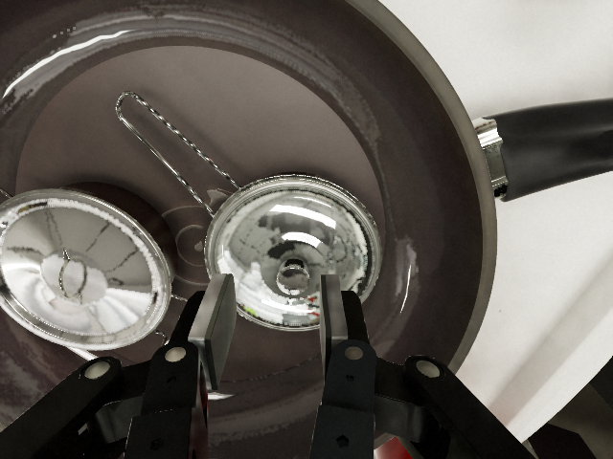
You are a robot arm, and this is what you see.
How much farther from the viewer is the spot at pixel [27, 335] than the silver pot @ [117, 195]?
43 mm
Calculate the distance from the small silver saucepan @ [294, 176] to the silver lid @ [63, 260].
128 mm
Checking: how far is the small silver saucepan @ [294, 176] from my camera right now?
197 mm
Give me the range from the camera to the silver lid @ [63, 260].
204 mm
